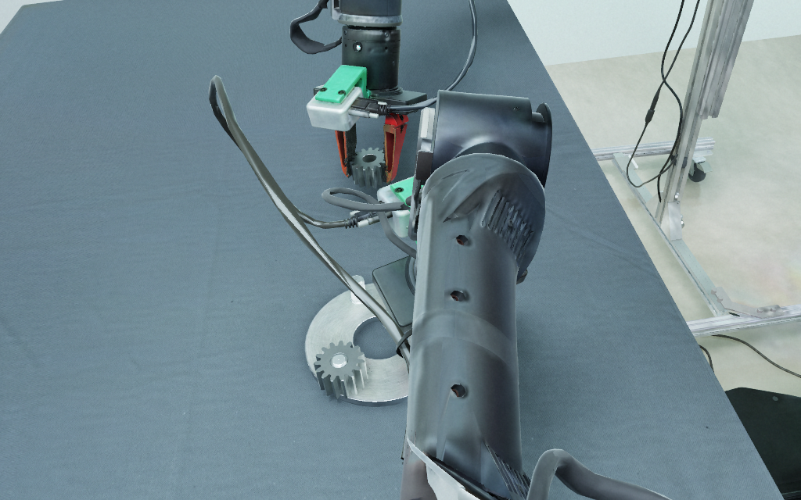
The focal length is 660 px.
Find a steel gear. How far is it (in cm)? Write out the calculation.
Pixel: (350, 380)
Opposite edges: (336, 346), (346, 398)
Span in the image = sqrt((346 - 336)^2 + (398 - 346)^2) = 53 px
True span ≈ 4.4 cm
Distance from the camera = focal length * true span / span in the image = 660 * 4.4 / 53 = 54.8 cm
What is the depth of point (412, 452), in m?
0.241
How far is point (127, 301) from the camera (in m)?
0.667
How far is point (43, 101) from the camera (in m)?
0.992
